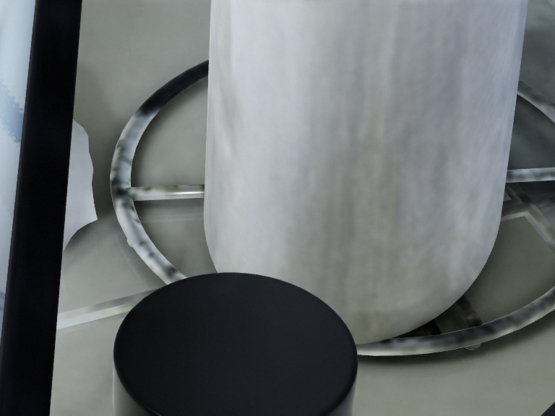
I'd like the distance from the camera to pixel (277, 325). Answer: about 50.3 cm
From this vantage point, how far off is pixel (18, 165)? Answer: about 33.8 cm
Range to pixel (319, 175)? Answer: about 59.3 cm
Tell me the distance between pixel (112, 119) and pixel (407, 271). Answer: about 11.7 cm
